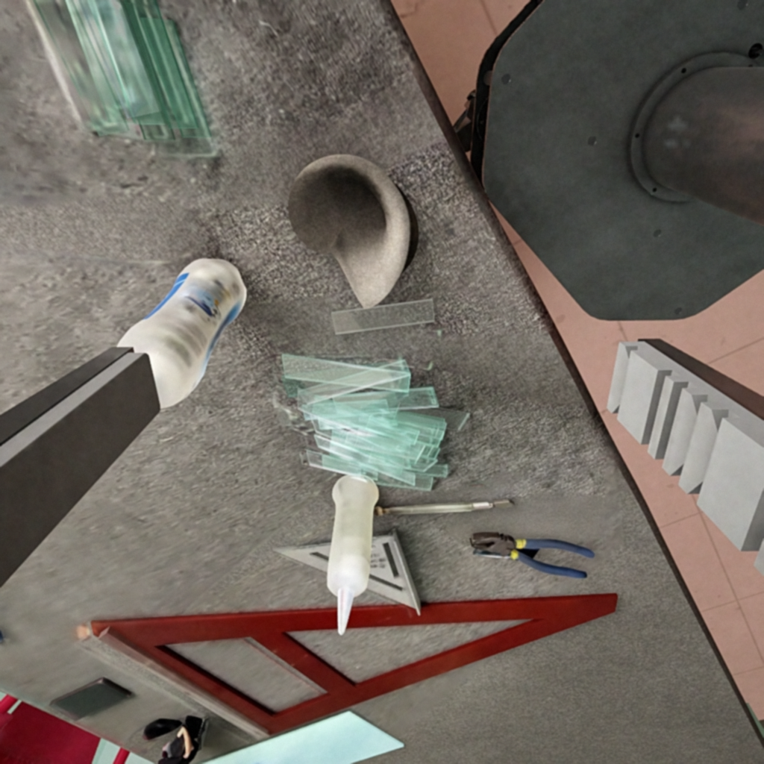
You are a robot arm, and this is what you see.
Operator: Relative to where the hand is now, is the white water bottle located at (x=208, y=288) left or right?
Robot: For the white water bottle located at (x=208, y=288), it's left.
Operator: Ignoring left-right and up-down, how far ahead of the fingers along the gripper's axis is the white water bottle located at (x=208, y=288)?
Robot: Something like 33.6 centimeters.
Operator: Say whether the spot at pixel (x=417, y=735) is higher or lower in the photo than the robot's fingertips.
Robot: The spot at pixel (x=417, y=735) is lower in the photo.
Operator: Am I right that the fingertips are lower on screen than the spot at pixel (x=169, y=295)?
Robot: Yep.
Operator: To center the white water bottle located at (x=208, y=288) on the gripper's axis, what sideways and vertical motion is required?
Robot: To line the gripper up with the white water bottle located at (x=208, y=288) in its own frame, it should move 14.8 centimeters left and 6.2 centimeters down.
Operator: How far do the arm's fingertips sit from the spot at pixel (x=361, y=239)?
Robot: Roughly 38.6 centimeters.
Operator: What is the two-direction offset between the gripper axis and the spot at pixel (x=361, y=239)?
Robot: To line the gripper up with the spot at pixel (x=361, y=239) in its own frame, it should move 1.9 centimeters left and 2.8 centimeters down.
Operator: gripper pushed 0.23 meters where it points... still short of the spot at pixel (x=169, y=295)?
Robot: Yep
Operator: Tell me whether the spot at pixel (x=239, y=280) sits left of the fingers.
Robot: Yep
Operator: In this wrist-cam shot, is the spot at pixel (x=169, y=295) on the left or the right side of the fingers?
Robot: Left, as far as I can tell.
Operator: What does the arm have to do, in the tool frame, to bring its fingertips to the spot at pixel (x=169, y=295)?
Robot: In the end effector's own frame, reaching the spot at pixel (x=169, y=295) takes a move of 17.3 centimeters left, 6.4 centimeters down and 31.6 centimeters forward.
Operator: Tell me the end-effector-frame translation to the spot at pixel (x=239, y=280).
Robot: The fingertips will meet the spot at pixel (x=239, y=280) after a gripper-frame move of 13.4 centimeters left, 6.5 centimeters down and 38.0 centimeters forward.
